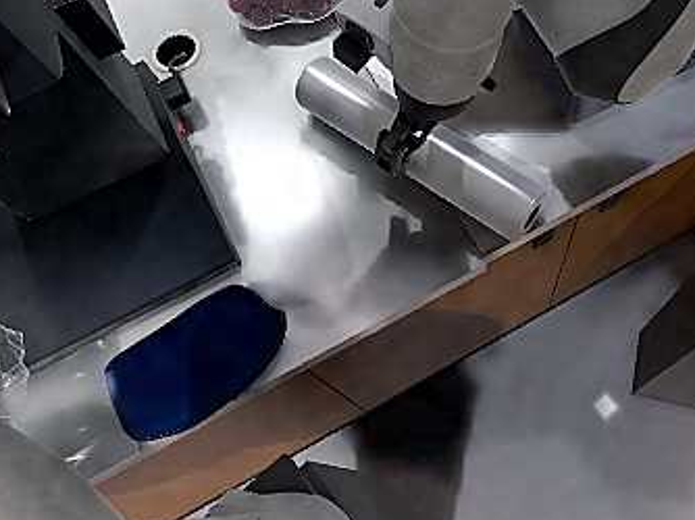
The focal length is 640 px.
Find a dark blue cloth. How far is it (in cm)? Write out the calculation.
Position in the image: (227, 348)
Edges: (170, 320), (225, 405)
Span in the image = sqrt((225 - 170)^2 + (405 - 320)^2) = 101 px
Physical span: about 10.4 cm
Depth = focal length * physical span / span in the image = 640 * 10.4 / 101 = 65.9 cm
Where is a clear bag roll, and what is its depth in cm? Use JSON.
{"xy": [456, 146], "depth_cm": 66.7}
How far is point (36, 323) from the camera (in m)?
0.65
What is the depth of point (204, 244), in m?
0.67
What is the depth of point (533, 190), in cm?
64.3
